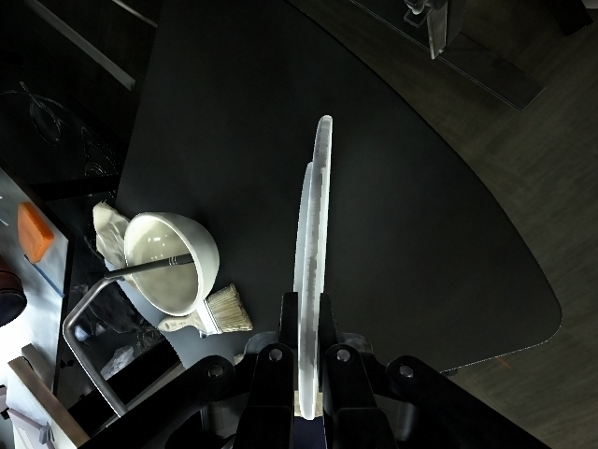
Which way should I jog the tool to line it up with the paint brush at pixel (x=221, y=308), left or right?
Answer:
Left.
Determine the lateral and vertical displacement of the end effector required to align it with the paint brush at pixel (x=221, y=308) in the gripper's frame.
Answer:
Left 0.110 m, then down 0.143 m.
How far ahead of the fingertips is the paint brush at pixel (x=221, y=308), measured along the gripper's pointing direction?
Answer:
0.211 m.
